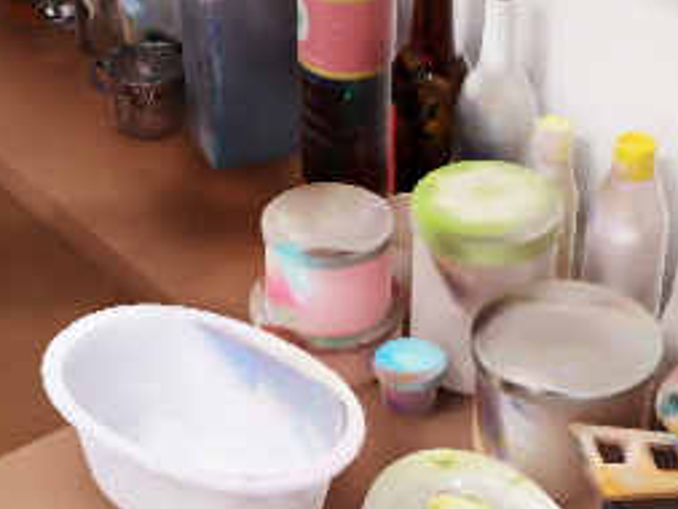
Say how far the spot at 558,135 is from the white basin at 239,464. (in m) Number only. 0.35
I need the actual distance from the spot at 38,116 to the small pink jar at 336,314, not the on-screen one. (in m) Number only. 0.48
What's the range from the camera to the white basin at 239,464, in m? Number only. 1.48
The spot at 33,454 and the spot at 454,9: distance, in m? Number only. 0.48
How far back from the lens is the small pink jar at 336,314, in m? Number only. 1.52
